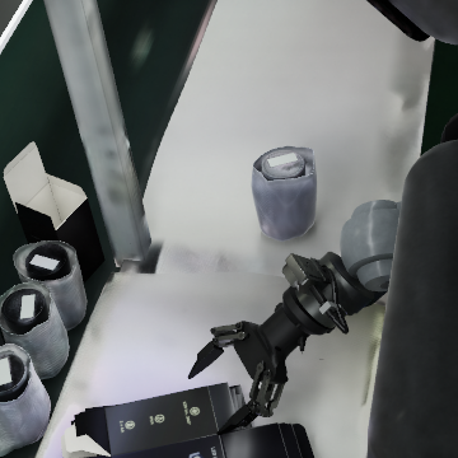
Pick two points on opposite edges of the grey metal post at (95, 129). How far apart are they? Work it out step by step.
Real size ~ 6.5 cm
Opposite edges: (80, 134), (124, 122)
Size in pixels = sqrt((124 - 80)**2 + (134 - 122)**2) = 46 px
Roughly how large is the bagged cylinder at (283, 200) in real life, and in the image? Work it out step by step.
Real size ~ 14.2 cm
Opposite edges: (283, 146), (283, 241)
Size in pixels = 241 - 146 = 95 px
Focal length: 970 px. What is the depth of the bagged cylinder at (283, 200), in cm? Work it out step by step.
Depth = focal length * real size / size in pixels = 970 * 14.2 / 95 = 145.0 cm
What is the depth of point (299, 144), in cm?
160.7
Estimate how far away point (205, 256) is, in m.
1.471
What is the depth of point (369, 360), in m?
1.285
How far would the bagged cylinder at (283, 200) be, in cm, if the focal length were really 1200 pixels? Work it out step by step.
Depth = focal length * real size / size in pixels = 1200 * 14.2 / 95 = 179.4 cm
